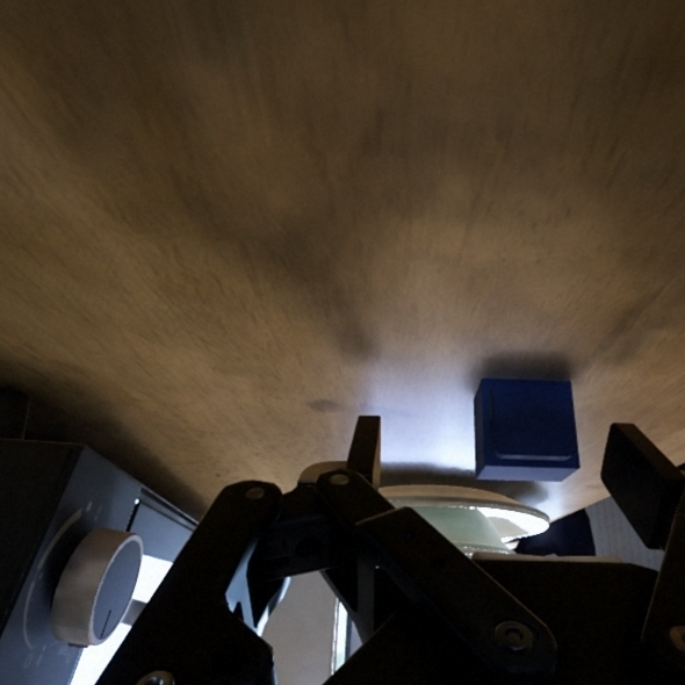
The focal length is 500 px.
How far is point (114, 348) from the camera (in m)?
0.160
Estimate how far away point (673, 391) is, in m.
0.181
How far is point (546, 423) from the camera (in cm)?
16.2
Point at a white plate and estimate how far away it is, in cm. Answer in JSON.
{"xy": [519, 519], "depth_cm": 36.7}
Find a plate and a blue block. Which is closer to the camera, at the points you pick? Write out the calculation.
Plate: pixel (423, 494), depth ~ 29.1 cm
Blue block: pixel (507, 446), depth ~ 15.9 cm
Depths: 15.9 < 29.1
Closer: blue block
